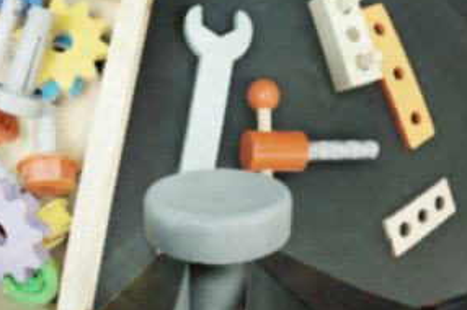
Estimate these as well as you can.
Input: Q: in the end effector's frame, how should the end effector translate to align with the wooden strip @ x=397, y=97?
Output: Right: 15.9 centimeters, up: 2.0 centimeters
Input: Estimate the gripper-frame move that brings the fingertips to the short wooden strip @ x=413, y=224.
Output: Right: 17.0 centimeters, down: 7.1 centimeters, forward: 14.8 centimeters
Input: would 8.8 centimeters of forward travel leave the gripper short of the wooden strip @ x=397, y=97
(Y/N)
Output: Y
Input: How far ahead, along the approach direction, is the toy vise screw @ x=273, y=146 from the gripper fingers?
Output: Approximately 13.2 centimeters
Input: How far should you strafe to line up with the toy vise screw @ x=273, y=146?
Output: Right: 5.1 centimeters
